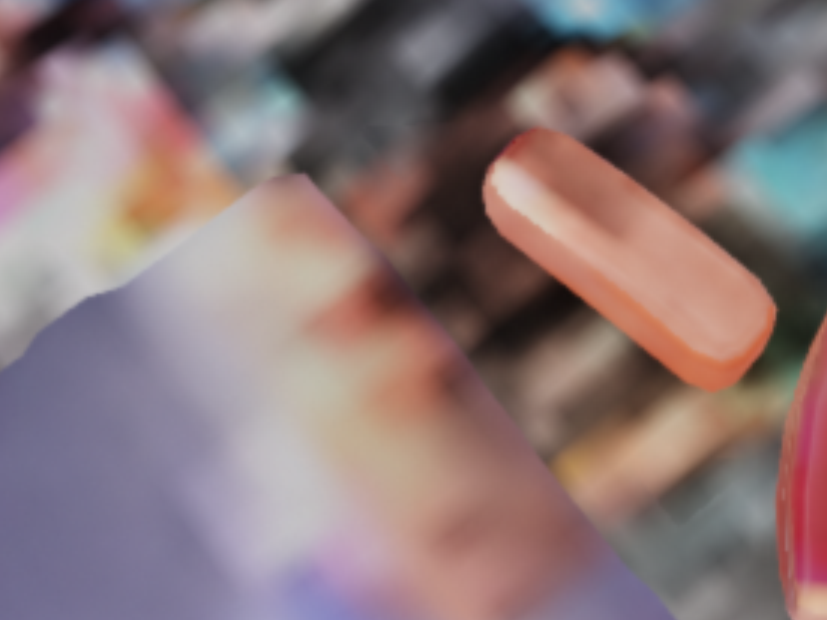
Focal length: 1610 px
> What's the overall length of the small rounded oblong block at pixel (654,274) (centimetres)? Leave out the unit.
3.3
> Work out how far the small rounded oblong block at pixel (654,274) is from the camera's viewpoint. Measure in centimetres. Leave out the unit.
15.7
